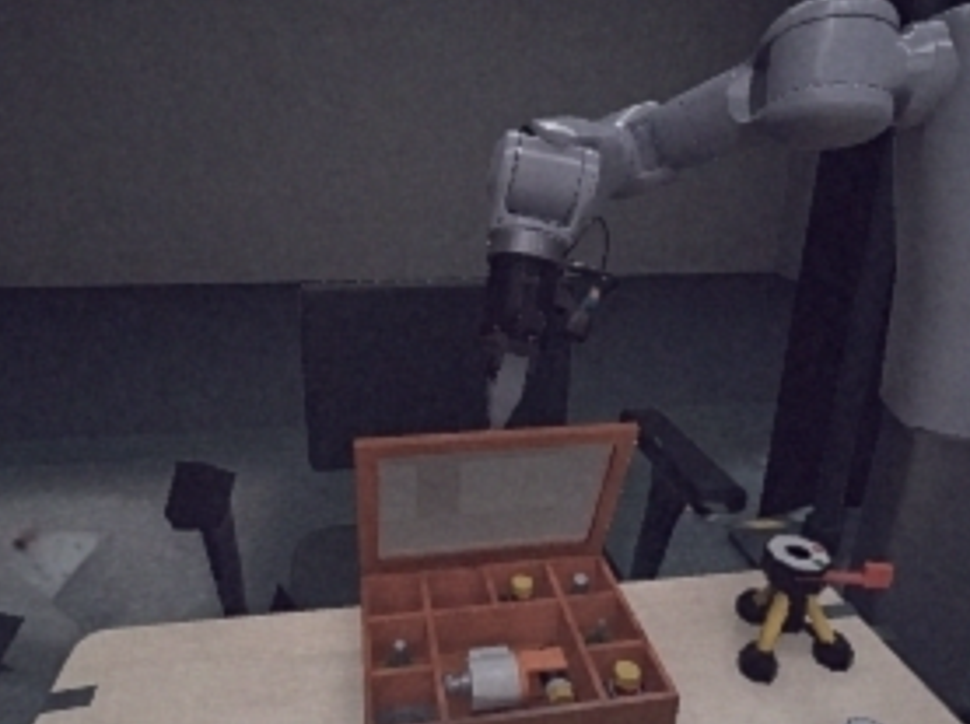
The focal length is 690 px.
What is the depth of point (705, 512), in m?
0.826
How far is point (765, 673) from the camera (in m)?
0.642
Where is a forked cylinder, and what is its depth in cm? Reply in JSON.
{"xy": [481, 673], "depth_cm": 59.8}
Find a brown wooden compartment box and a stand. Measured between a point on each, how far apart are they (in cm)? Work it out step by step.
Brown wooden compartment box: pixel (576, 494), depth: about 68.4 cm
Stand: pixel (789, 557), depth: about 64.7 cm
Gap across the image: about 20.2 cm
Depth gap = 68.4 - 64.7 = 3.7 cm
Total distance = sqrt(gap across the image^2 + depth gap^2) = sqrt(20.2^2 + 3.7^2) = 20.5 cm
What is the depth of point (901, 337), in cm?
74.2
